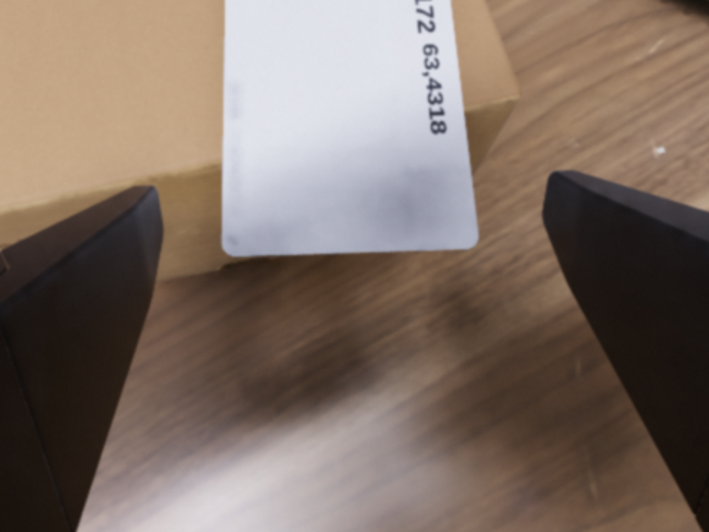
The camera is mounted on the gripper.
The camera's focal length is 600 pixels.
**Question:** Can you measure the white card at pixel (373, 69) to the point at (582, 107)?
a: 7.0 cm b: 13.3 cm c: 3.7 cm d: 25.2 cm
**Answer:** b

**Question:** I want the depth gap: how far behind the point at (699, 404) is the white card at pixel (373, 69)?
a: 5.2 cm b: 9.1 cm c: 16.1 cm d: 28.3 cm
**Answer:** a

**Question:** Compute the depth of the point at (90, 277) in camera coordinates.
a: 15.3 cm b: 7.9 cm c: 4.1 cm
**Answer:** b

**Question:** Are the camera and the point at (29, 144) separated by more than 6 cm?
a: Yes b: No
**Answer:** a

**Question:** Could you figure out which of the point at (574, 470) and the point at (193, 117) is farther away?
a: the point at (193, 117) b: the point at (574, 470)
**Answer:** b

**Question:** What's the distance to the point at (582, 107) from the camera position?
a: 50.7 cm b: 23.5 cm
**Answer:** b

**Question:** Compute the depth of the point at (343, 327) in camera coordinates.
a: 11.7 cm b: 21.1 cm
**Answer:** b

